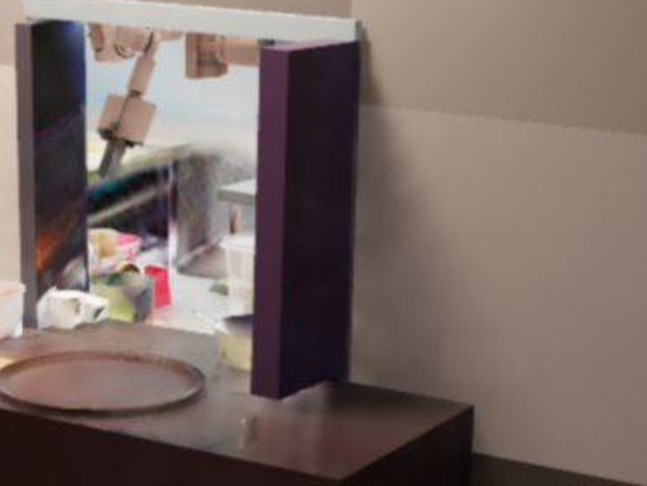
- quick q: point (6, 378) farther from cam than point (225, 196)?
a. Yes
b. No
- b. No
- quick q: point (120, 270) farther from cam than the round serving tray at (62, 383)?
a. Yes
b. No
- a. Yes
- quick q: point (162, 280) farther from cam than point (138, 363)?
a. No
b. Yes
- b. Yes
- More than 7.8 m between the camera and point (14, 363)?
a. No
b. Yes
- a. No
